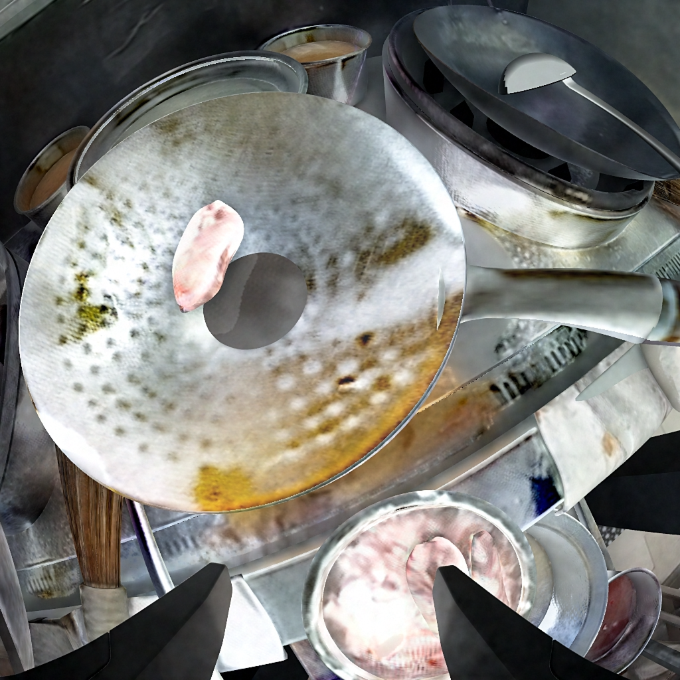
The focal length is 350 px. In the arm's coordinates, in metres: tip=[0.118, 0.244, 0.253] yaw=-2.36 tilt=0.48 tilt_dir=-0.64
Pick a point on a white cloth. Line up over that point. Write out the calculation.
White cloth: at (625, 421)
Spot straight below the gripper: (360, 498)
Gap right in the picture ~ 0.261 m
Gap up in the picture ~ 0.047 m
Picture right, in the arm's axes = (cos(yaw), sin(yaw)) = (cos(-2.36), sin(-2.36)) = (-0.710, -0.704)
Picture up, in the arm's axes = (-sin(yaw), cos(yaw)) = (0.704, -0.710)
Move = gap right * picture right + gap up * picture up = 0.261 * (-0.710, -0.704) + 0.047 * (0.704, -0.710) = (-0.152, -0.217) m
Goal = tip + move = (0.118, 0.244) + (-0.152, -0.217) = (-0.034, 0.027) m
Distance to move = sqrt((-0.152)**2 + (-0.217)**2) = 0.265 m
Lined up already (within 0.02 m)? 0.265 >= 0.02, so no
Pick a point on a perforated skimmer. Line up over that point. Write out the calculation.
Perforated skimmer: at (109, 319)
Spot straight below the gripper: (360, 498)
Gap right in the picture ~ -0.139 m
Gap up in the picture ~ 0.104 m
Picture right, in the arm's axes = (cos(yaw), sin(yaw)) = (cos(-2.36), sin(-2.36)) = (-0.710, -0.704)
Picture up, in the arm's axes = (-sin(yaw), cos(yaw)) = (0.704, -0.710)
Move = gap right * picture right + gap up * picture up = -0.139 * (-0.710, -0.704) + 0.104 * (0.704, -0.710) = (0.172, 0.024) m
Goal = tip + move = (0.118, 0.244) + (0.172, 0.024) = (0.290, 0.268) m
Distance to move = sqrt(0.172**2 + 0.024**2) = 0.174 m
Lined up already (within 0.02 m)? 0.174 >= 0.02, so no
